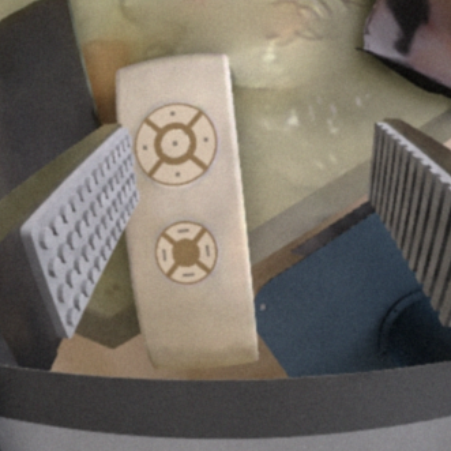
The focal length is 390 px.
Getting the TCP in line with the surface at (138, 277) takes 4.6 centimeters left and 5.6 centimeters down.
The sideways and vertical offset from the gripper's axis to the crumpled brown cloth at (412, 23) is 7.6 centimeters right and 4.0 centimeters up.
Aiming the end effector at the cream remote control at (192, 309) requires, in the camera image, a move down.
